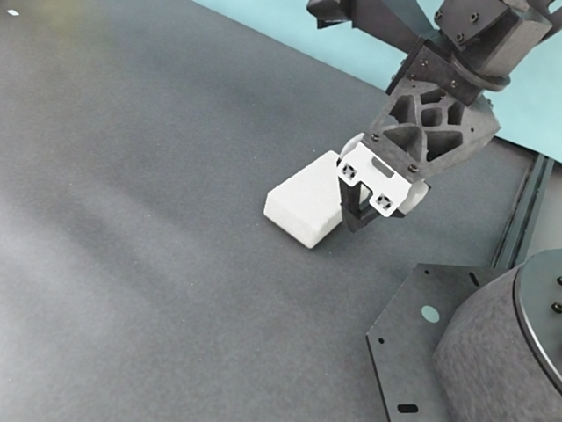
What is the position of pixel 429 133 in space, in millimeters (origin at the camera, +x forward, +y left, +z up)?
(239, -93, 49)

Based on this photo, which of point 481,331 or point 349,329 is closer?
point 481,331

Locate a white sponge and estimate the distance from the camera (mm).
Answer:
(315, 208), 336 mm

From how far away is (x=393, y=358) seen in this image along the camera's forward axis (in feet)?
0.78

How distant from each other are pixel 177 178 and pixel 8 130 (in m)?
0.18

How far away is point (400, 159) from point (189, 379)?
19.4cm

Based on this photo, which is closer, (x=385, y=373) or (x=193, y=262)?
(x=385, y=373)

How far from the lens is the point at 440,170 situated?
0.773 ft

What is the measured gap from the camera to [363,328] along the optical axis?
29.7 centimetres

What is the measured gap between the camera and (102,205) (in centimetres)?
33.3

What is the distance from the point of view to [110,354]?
24.7 centimetres

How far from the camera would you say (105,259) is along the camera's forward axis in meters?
0.29

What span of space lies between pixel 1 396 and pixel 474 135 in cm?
32.8

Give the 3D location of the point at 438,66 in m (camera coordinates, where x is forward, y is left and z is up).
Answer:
(0.242, -0.100, 0.091)

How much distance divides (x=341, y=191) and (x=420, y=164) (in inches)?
2.94

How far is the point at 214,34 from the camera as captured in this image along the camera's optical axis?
627 millimetres

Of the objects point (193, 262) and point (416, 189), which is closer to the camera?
point (416, 189)

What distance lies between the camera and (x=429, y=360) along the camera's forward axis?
241mm
